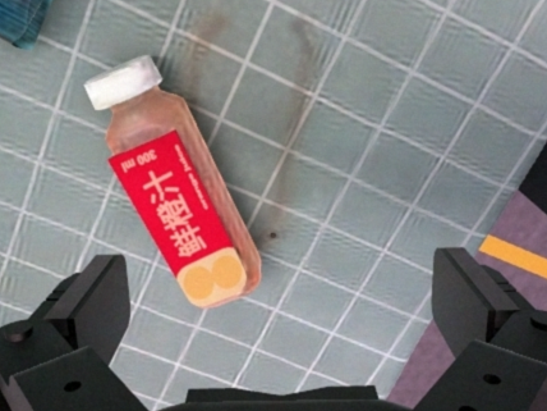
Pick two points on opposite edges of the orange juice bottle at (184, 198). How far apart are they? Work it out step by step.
True size ≈ 5.4 cm
Edge pixels: (141, 219), (222, 180)
Apparent size = √((222 - 141)² + (219 - 180)²) = 90 px
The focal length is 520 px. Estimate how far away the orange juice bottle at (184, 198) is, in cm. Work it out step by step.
Depth = focal length × true size / apparent size = 520 × 5.4 / 90 = 31.2 cm
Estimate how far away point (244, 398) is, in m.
0.084
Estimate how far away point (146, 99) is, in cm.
29.1
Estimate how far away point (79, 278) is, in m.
0.127
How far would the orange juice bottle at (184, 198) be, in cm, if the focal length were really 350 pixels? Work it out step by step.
Depth = focal length × true size / apparent size = 350 × 5.4 / 90 = 21.0 cm
